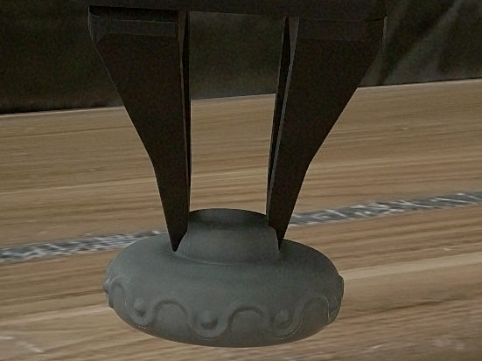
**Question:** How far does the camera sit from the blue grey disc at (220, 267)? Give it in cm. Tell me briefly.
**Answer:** The blue grey disc at (220, 267) sits about 41.5 cm away.

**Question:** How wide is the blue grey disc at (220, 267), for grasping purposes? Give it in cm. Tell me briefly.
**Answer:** Just about 6.0 cm.

